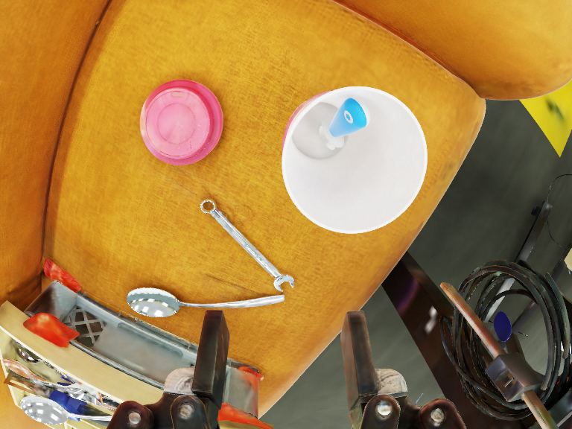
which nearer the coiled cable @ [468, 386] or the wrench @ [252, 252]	the coiled cable
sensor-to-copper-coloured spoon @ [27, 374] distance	285 millimeters
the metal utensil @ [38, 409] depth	263 millimeters
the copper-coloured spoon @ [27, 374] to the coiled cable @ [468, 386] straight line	618 millimeters
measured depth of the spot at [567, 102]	759 millimeters
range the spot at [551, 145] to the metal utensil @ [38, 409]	1681 millimeters
